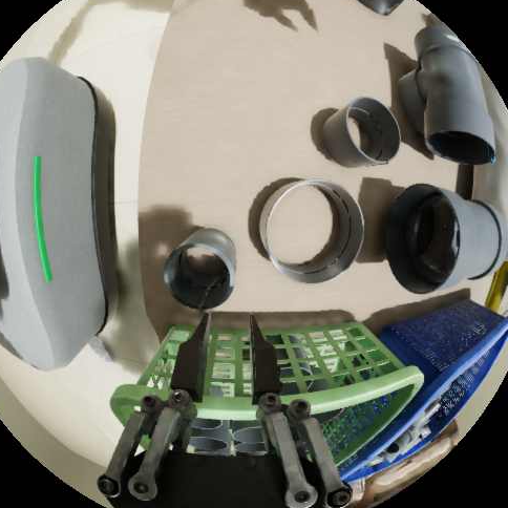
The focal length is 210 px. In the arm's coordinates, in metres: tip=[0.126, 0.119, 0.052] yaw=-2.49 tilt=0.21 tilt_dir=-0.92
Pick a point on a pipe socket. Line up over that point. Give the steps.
Pipe socket: pixel (202, 296)
Where the gripper would land: (231, 291)
Offset right in the image ≈ -0.028 m
Offset up in the image ≈ -0.014 m
Image right, in the arm's axes = (cos(yaw), sin(yaw)) = (cos(-2.49), sin(-2.49)) = (-0.795, -0.606)
Image up, in the arm's axes = (-sin(yaw), cos(yaw)) = (0.606, -0.795)
Move = offset right × image right + offset up × image up = -0.028 × (-0.795, -0.606) + (-0.014) × (0.606, -0.795) = (0.014, 0.028) m
Target = tip + move = (0.126, 0.119) + (0.014, 0.028) = (0.140, 0.147) m
Length of the move = √(0.014² + 0.028²) = 0.031 m
Lined up before the move (within 0.02 m)? 0.031 ≥ 0.02, so no
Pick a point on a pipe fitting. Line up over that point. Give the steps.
Pipe fitting: pixel (422, 107)
Where the gripper would land: (231, 291)
Offset right in the image ≈ 0.246 m
Offset up in the image ≈ 0.216 m
Image right, in the arm's axes = (cos(yaw), sin(yaw)) = (cos(-2.49), sin(-2.49)) = (-0.795, -0.606)
Image up, in the arm's axes = (-sin(yaw), cos(yaw)) = (0.606, -0.795)
Move = offset right × image right + offset up × image up = 0.246 × (-0.795, -0.606) + 0.216 × (0.606, -0.795) = (-0.065, -0.321) m
Target = tip + move = (0.126, 0.119) + (-0.065, -0.321) = (0.061, -0.202) m
Length of the move = √((-0.065)² + (-0.321)²) = 0.328 m
Lined up before the move (within 0.02 m)? 0.328 ≥ 0.02, so no
